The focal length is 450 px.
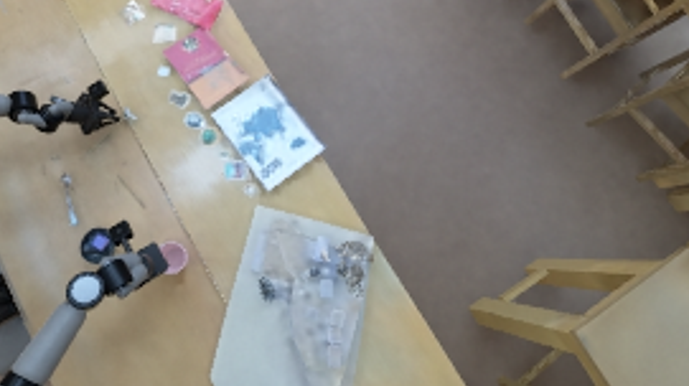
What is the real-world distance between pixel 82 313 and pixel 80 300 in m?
0.025

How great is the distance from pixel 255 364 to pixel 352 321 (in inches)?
10.77

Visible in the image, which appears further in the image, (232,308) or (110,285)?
(232,308)

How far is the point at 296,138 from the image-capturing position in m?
1.280

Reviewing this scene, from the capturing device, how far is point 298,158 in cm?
126.9

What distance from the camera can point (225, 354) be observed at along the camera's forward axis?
1.200 m

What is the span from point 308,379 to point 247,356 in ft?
0.550

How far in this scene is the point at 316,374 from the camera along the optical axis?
1.239 meters

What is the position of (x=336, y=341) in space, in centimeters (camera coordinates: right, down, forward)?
(-3.7, 36.9, 120.9)

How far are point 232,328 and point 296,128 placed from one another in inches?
22.30

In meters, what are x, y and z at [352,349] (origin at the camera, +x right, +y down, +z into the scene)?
(0.002, 0.405, 1.269)

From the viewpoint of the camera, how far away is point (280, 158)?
49.73 inches

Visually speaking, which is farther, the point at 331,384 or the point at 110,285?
the point at 331,384

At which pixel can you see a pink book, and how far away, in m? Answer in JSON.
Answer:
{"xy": [207, 72], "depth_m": 1.263}

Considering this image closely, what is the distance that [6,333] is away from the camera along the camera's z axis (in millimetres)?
1562

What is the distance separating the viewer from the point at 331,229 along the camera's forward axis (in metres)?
1.297

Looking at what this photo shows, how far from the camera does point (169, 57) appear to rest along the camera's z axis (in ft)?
4.079

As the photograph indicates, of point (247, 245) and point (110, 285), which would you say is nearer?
point (110, 285)

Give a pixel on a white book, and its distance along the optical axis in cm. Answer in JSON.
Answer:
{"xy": [247, 125], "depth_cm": 125.6}
